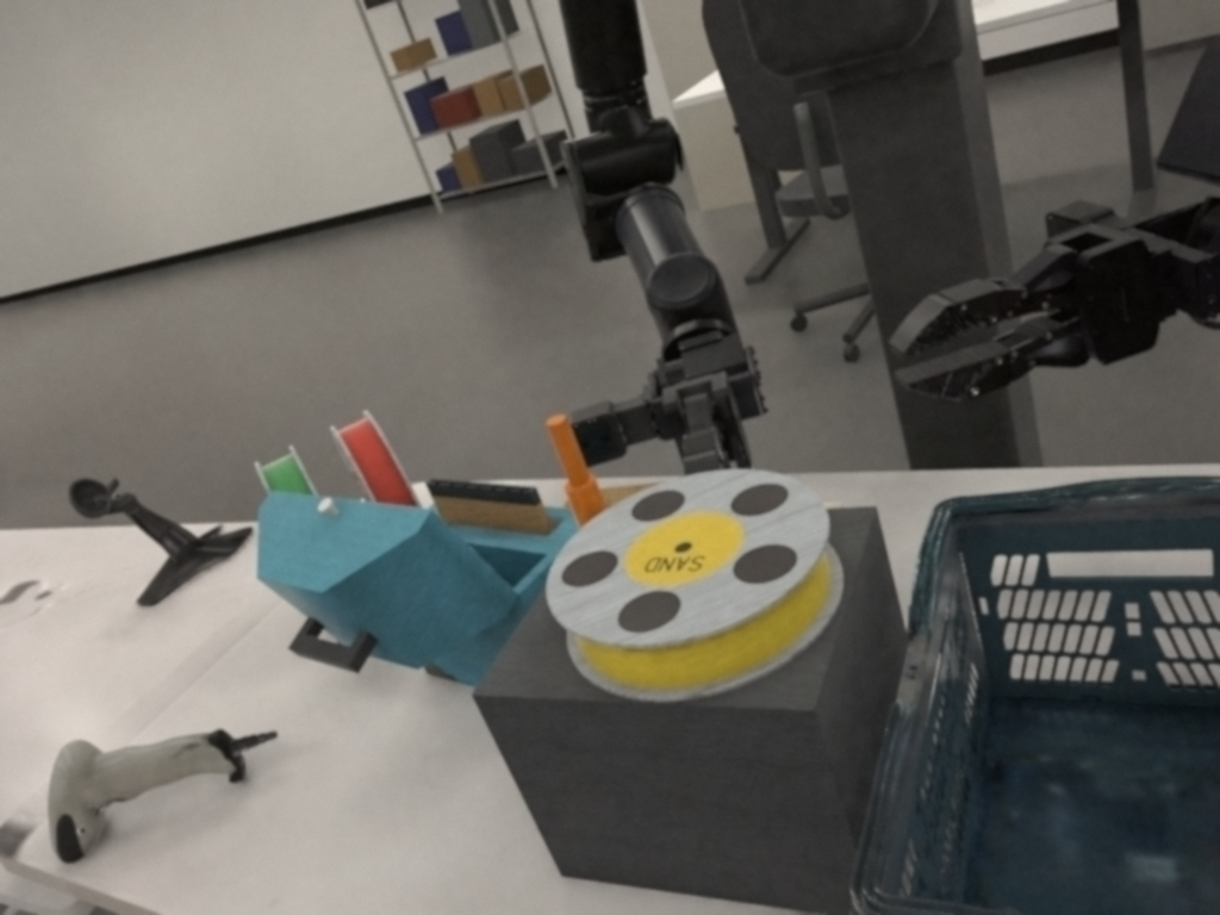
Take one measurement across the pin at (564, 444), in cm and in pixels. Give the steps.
Physical size ≈ 5.2 cm
Endpoints: (554, 416), (581, 485)
Apparent size = √((581 - 554)² + (485 - 416)²) = 74 px
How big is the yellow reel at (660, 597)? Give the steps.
Physical size ≈ 15.0 cm
Endpoints: (567, 629), (827, 542)
Apparent size = √((827 - 567)² + (629 - 542)²) = 274 px
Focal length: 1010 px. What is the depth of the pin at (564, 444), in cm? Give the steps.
Distance from the camera = focal length · physical size / apparent size = 1010 · 5.2 / 74 = 71.0 cm
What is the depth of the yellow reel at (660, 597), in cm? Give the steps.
Distance from the camera = focal length · physical size / apparent size = 1010 · 15.0 / 274 = 55.3 cm
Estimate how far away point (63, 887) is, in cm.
84.8
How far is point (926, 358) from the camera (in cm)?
131.9
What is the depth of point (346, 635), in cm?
77.3
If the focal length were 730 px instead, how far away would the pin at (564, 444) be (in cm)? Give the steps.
Distance from the camera = focal length · physical size / apparent size = 730 · 5.2 / 74 = 51.3 cm
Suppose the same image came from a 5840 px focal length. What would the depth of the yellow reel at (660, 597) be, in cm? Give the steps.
Distance from the camera = focal length · physical size / apparent size = 5840 · 15.0 / 274 = 319.7 cm
